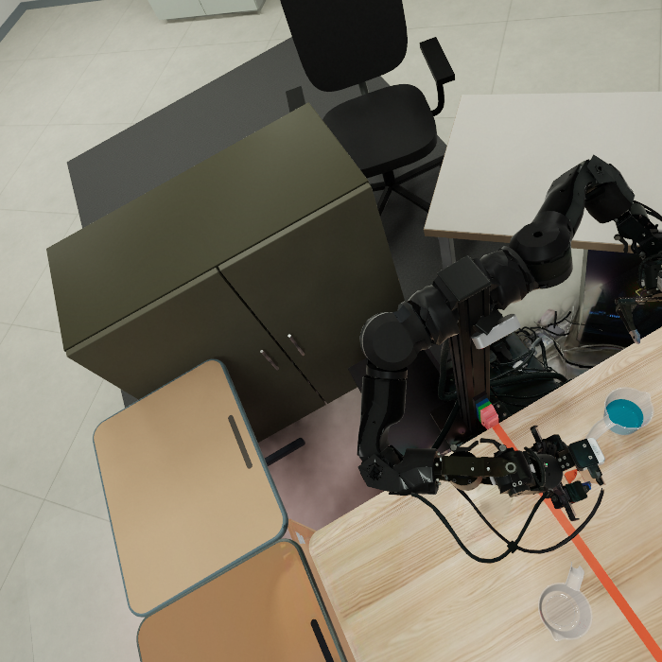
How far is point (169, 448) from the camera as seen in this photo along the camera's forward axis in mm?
1467

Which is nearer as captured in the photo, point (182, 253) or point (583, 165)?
point (583, 165)

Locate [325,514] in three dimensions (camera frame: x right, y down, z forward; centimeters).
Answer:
(-2.1, 71.0, 201.6)

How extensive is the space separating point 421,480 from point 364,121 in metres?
1.850

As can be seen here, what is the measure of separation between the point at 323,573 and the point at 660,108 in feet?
5.447

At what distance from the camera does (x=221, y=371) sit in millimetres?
1540

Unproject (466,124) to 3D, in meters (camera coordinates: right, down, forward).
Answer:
(0.464, -0.708, 1.769)

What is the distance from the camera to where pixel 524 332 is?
83.56 inches

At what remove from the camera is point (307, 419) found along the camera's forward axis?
2.222m

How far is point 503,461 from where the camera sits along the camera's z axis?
32.01 inches

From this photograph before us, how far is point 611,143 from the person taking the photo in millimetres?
1571

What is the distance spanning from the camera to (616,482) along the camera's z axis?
113.1 centimetres

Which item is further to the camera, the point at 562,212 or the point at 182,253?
the point at 182,253

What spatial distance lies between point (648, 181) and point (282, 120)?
3.526 feet

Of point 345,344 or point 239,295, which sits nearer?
point 239,295

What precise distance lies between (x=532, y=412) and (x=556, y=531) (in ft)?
0.882

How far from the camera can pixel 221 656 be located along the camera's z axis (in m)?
1.182
